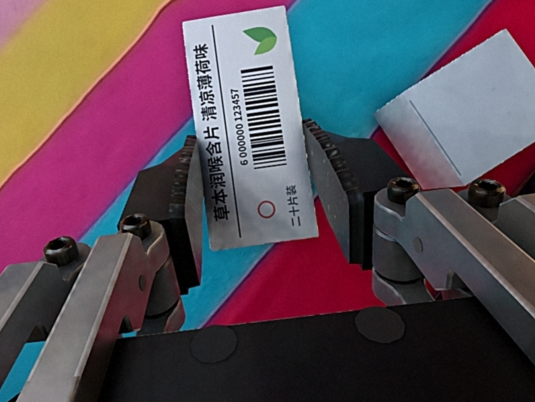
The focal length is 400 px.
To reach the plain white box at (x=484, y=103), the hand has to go right.
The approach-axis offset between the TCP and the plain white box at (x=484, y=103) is 0.006 meters.
